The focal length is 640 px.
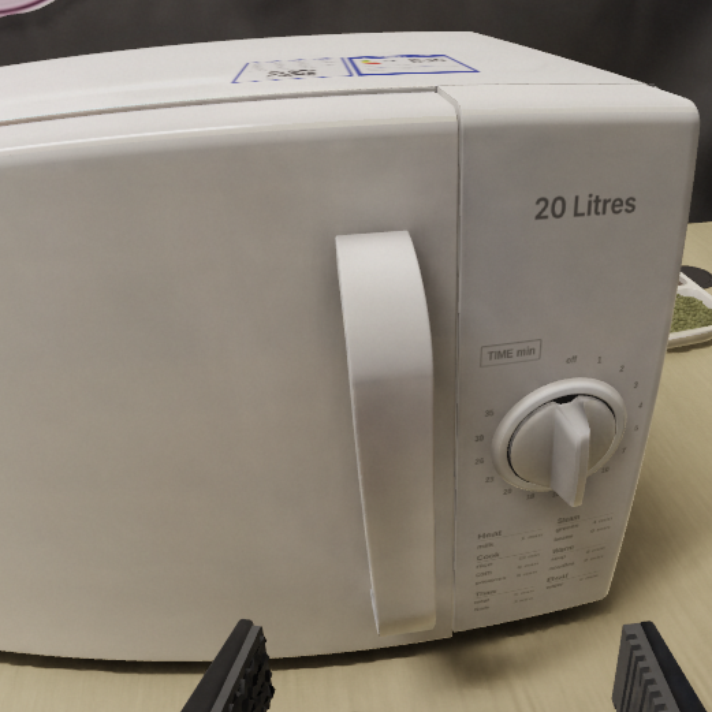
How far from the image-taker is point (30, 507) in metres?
0.219

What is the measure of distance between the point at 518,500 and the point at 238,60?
9.01 inches

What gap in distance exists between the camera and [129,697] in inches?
10.77

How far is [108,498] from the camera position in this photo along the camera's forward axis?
0.712 feet

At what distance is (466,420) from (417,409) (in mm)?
54

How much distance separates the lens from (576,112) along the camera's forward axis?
15.8 centimetres

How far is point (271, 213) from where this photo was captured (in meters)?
0.167

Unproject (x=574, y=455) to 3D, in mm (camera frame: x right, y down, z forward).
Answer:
(70, 35, 201)

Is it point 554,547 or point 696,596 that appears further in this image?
point 696,596

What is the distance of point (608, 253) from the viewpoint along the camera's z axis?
0.597 ft

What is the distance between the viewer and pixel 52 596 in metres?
0.247

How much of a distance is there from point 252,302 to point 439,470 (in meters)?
0.090

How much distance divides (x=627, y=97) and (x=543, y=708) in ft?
0.843

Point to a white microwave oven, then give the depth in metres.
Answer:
(457,343), 0.196 metres

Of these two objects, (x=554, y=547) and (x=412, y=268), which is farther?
(x=554, y=547)

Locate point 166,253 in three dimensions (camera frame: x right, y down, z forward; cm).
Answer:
(-5.3, -2.6, 17.0)

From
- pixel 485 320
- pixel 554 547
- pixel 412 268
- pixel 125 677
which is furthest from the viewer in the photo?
pixel 125 677

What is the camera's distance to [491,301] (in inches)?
7.36
